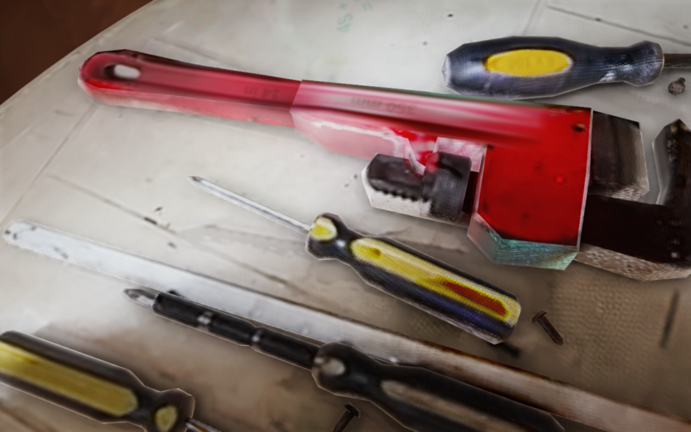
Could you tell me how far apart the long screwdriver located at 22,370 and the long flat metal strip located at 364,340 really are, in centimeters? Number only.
13.1

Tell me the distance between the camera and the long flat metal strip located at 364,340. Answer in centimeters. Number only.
20.9

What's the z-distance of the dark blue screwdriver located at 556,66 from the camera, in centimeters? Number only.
22.7

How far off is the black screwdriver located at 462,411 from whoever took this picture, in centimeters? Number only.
17.7

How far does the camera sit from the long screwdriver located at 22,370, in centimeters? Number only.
19.9

